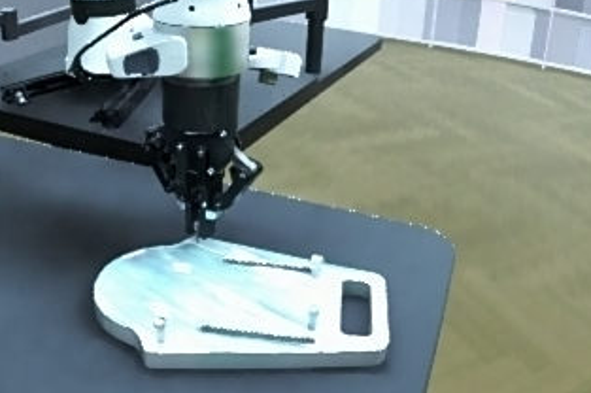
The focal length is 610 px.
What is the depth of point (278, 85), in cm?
114.1
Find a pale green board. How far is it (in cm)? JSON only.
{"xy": [218, 327], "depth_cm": 52.6}
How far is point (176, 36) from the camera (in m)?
0.50
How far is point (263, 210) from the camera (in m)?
0.75
